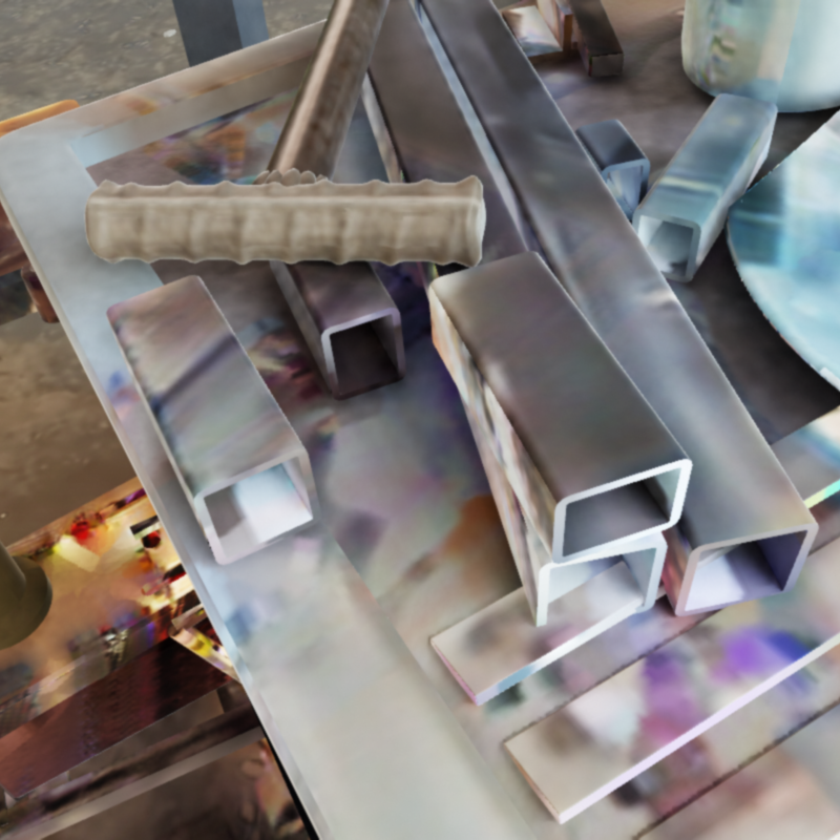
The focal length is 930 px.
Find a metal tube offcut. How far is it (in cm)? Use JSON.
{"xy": [232, 431], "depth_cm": 18.6}
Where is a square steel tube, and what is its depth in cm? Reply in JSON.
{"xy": [549, 425], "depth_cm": 16.5}
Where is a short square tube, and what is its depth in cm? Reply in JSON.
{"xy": [715, 180], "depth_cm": 24.7}
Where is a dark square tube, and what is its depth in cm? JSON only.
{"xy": [345, 327], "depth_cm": 22.1}
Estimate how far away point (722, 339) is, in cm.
23.6
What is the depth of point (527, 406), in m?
0.168
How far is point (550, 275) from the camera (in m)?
0.192
